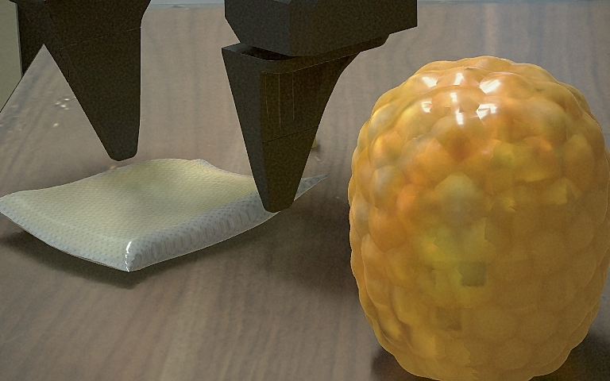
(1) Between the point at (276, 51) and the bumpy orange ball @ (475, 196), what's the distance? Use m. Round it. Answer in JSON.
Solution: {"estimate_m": 0.13}
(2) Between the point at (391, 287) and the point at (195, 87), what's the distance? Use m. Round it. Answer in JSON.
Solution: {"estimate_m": 0.37}
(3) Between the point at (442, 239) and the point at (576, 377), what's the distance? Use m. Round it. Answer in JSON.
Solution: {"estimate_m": 0.07}
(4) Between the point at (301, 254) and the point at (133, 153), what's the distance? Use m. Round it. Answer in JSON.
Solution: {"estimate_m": 0.11}
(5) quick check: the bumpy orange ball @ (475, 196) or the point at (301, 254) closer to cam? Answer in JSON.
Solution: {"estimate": "bumpy orange ball @ (475, 196)"}
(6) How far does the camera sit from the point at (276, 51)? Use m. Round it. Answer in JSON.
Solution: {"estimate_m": 0.82}
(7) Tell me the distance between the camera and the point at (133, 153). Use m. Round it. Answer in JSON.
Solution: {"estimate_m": 0.95}
